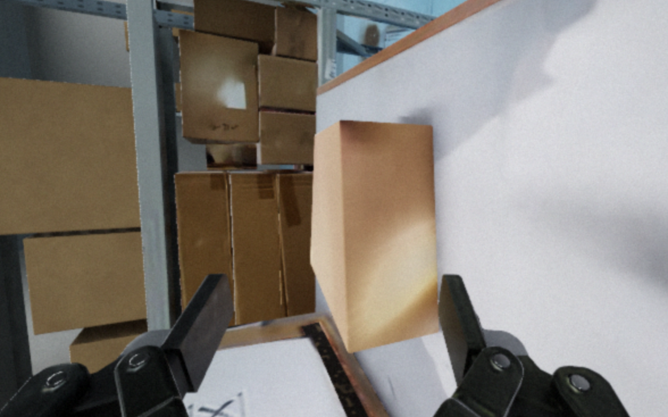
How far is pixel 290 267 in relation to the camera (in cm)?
107.3

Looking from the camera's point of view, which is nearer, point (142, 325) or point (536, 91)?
point (536, 91)

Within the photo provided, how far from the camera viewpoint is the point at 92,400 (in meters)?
0.094

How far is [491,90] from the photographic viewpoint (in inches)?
8.29

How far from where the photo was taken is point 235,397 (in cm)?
39.2

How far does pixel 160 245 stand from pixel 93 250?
166 mm

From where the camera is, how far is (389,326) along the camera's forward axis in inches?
10.37

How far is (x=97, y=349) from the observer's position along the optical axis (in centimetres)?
96.9

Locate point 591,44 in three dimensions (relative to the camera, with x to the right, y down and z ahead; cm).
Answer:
(12.6, -8.0, 14.9)

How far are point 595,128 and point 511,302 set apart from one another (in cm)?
11.4

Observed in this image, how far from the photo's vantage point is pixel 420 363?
1.018ft

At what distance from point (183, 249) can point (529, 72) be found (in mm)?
983

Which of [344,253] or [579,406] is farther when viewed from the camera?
[344,253]

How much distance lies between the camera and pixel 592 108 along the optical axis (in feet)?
0.492

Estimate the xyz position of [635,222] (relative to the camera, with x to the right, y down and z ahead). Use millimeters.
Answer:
(134, 6, 135)

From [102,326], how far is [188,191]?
488 mm

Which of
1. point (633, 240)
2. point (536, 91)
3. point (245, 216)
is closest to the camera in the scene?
point (633, 240)
